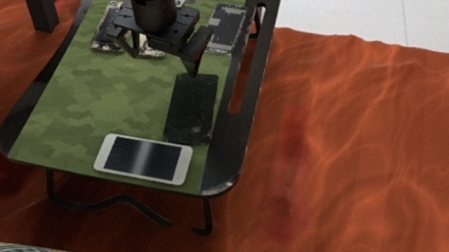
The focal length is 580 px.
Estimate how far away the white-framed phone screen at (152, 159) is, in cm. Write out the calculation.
True size ≈ 13.9 cm
Opposite edges: (99, 150), (188, 166)
Size in the image = √((188 - 99)² + (166 - 150)²) = 90 px
Depth = focal length × true size / size in the image = 580 × 13.9 / 90 = 89.6 cm
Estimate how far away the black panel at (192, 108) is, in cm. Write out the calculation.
True size ≈ 7.4 cm
Opposite edges: (169, 105), (214, 111)
Size in the image = √((214 - 169)² + (111 - 105)²) = 45 px
Depth = focal length × true size / size in the image = 580 × 7.4 / 45 = 95.4 cm
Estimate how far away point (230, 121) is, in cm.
91.8
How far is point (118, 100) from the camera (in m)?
0.969
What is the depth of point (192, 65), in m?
0.763
